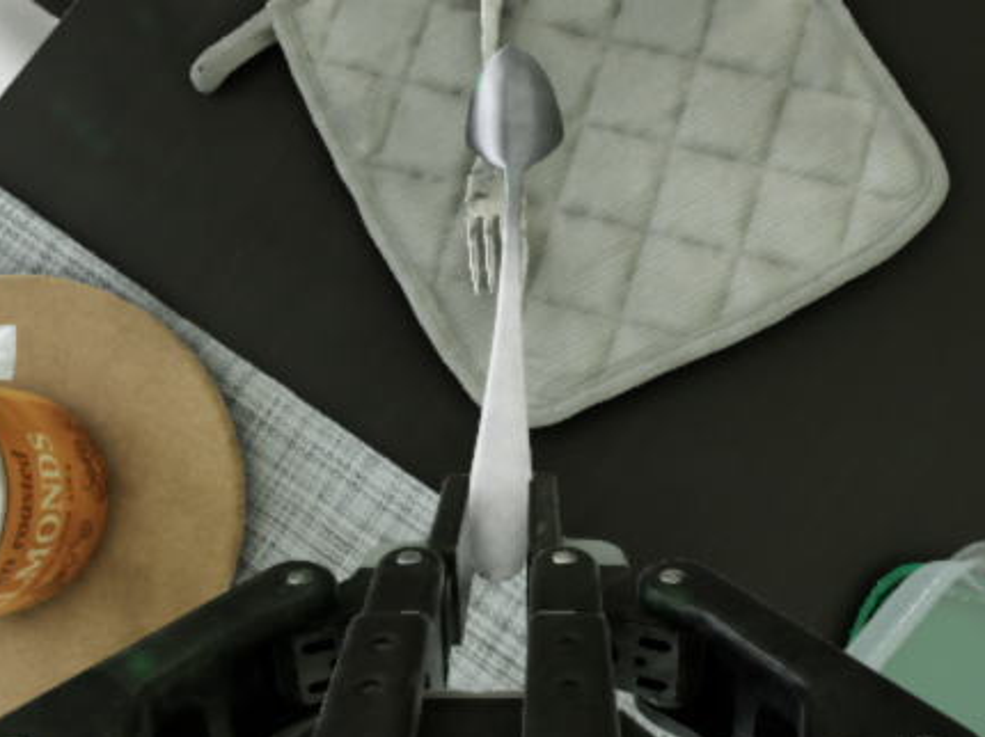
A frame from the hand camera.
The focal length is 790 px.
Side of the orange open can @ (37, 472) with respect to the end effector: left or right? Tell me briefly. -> Left for the orange open can.
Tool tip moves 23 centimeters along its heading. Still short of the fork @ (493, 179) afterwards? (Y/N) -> N.
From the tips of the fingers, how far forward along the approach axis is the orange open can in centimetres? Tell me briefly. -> Something like 7.2 centimeters.
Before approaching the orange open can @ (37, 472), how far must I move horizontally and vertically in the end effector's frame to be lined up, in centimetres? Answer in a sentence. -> You'd move 15.5 centimeters left and 2.2 centimeters down.
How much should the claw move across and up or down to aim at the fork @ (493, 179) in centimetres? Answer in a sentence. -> Slide 0.7 centimeters left and 6.6 centimeters up.
